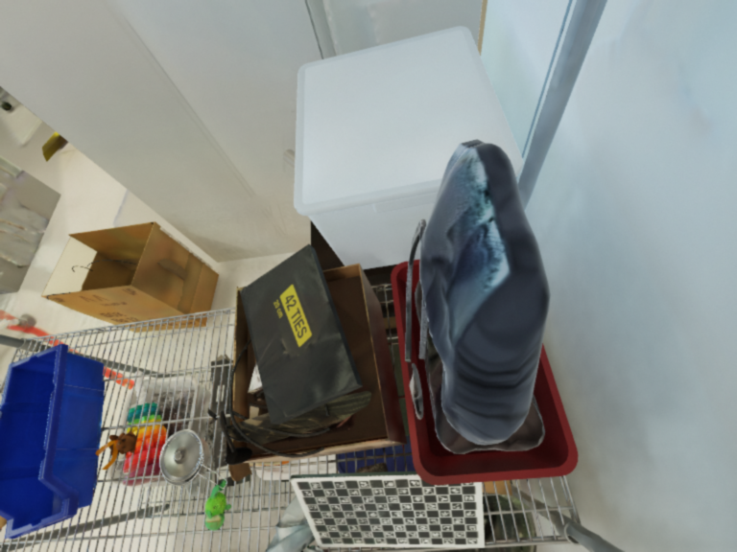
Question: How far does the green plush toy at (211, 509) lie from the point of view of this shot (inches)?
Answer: 25

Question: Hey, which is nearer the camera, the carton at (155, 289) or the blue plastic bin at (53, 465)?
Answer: blue plastic bin

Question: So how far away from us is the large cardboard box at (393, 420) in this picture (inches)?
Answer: 22

